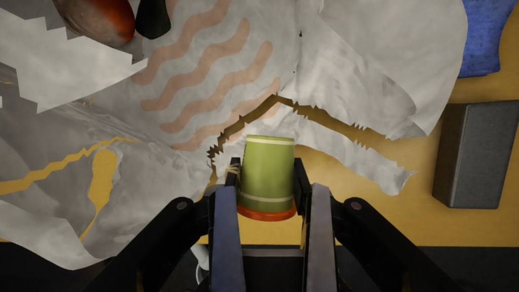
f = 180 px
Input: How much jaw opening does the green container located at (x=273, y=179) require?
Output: roughly 3.7 cm
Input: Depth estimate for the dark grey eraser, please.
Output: Depth: 20.9 cm.
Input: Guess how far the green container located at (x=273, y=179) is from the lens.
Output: Estimated at 11.9 cm.
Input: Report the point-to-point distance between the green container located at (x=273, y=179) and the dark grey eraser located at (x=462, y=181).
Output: My estimate is 24.4 cm.
